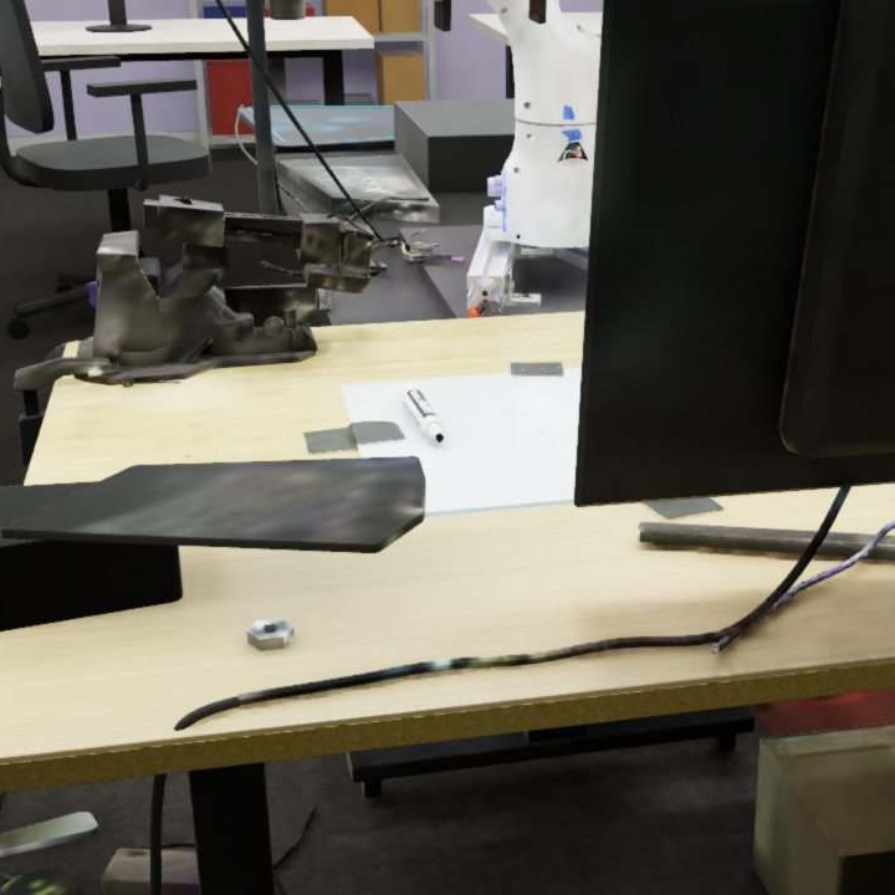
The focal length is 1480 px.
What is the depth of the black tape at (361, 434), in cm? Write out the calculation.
True size ≈ 7.8 cm
Edges: (306, 444), (398, 426)
Apparent size = √((398 - 306)² + (444 - 426)²) = 94 px
Distance from the camera = focal length × true size / apparent size = 1480 × 7.8 / 94 = 122.8 cm
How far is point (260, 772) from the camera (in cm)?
120.1
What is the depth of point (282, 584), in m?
0.963
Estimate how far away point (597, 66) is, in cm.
166.9
